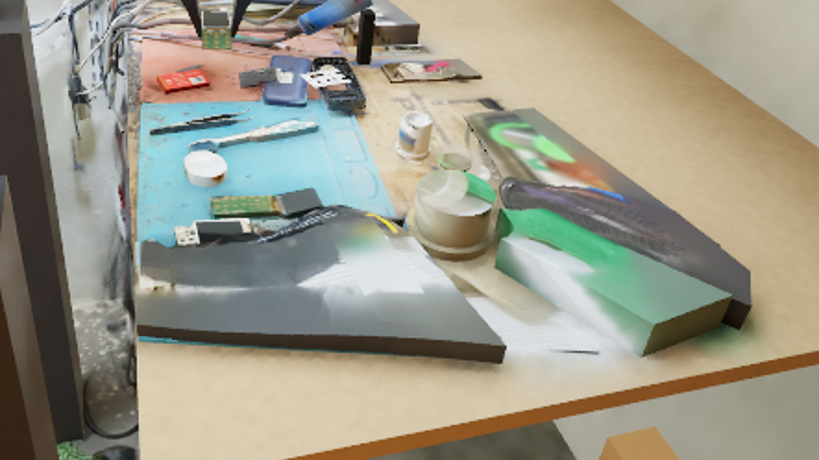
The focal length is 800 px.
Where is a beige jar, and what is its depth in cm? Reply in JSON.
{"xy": [450, 226], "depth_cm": 67.7}
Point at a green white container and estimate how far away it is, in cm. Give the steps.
Location: (638, 296)
Edge pixels: (497, 239), (703, 334)
Size in the image = √((703 - 497)² + (334 - 239)²) = 227 px
Actual size ≈ 17.5 cm
Distance from the camera = focal length · actual size / size in the image = 800 · 17.5 / 227 = 61.7 cm
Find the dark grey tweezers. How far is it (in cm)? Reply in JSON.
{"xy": [207, 121], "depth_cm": 84.1}
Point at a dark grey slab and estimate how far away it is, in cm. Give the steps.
Location: (359, 276)
Edge pixels: (135, 264), (456, 287)
Size in the image = √((456 - 135)² + (287 - 264)²) = 322 px
Actual size ≈ 25.2 cm
Distance from the camera = focal length · actual size / size in the image = 800 · 25.2 / 322 = 62.6 cm
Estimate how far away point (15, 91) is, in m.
1.047
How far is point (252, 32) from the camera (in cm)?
104.3
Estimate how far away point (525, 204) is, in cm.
73.4
